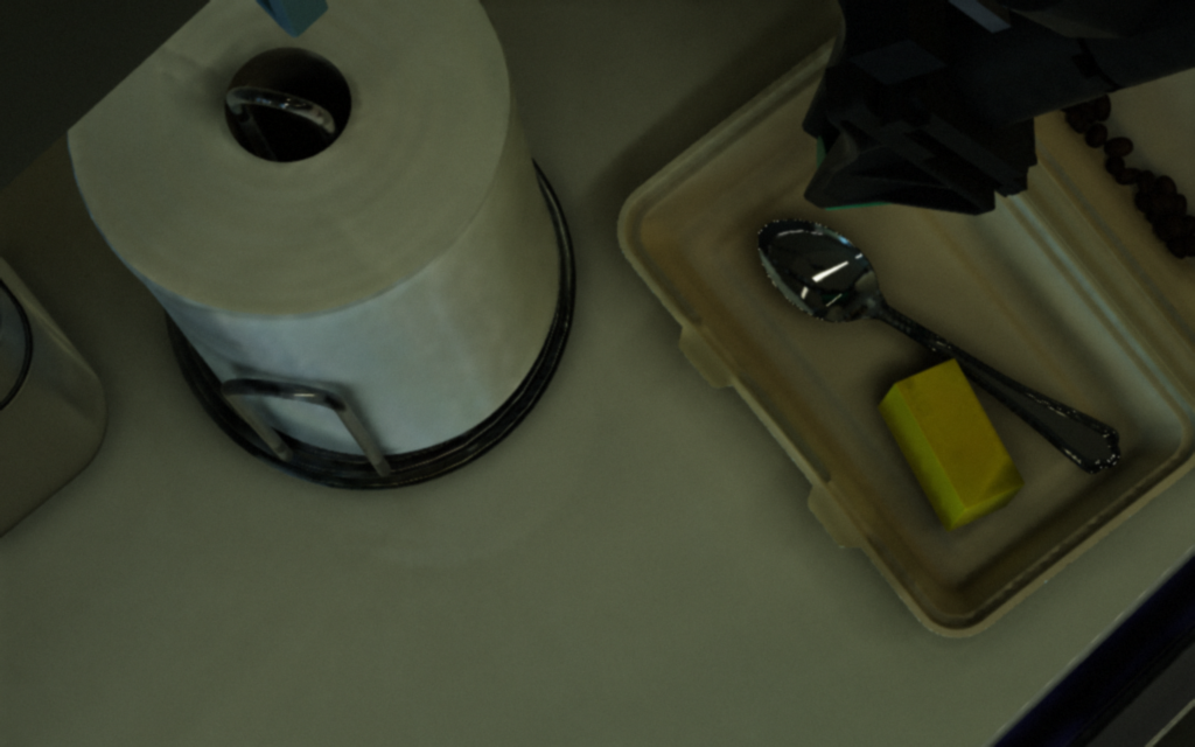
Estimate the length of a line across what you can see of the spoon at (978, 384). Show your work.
True size ≈ 16.6 cm
Edge pixels: (760, 229), (1099, 470)
Apparent size = √((1099 - 760)² + (470 - 229)²) = 416 px
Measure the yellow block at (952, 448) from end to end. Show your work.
True size ≈ 6.3 cm
Edge pixels: (912, 375), (989, 513)
Apparent size = √((989 - 912)² + (513 - 375)²) = 158 px
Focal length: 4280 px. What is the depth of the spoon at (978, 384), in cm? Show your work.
Depth = focal length · true size / apparent size = 4280 · 16.6 / 416 = 170.8 cm
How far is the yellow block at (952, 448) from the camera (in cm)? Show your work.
Depth = focal length · true size / apparent size = 4280 · 6.3 / 158 = 170.7 cm
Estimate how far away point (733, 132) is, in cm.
172.6
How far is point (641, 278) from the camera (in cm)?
174.5
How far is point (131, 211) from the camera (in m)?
1.429
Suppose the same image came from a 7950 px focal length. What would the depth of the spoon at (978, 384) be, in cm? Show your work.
Depth = focal length · true size / apparent size = 7950 · 16.6 / 416 = 317.2 cm
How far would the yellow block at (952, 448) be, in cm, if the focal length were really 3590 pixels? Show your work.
Depth = focal length · true size / apparent size = 3590 · 6.3 / 158 = 143.1 cm
